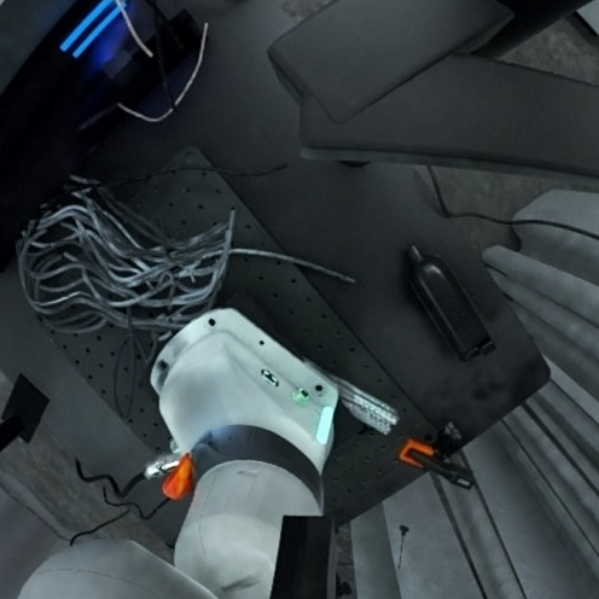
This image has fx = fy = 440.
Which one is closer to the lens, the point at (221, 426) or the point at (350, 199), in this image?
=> point at (221, 426)
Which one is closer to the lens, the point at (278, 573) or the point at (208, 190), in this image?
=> point at (278, 573)
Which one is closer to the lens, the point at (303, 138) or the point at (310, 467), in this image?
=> point at (303, 138)
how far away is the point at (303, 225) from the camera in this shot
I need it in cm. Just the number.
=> 47.6
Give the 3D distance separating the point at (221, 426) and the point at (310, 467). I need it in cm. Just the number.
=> 8.6
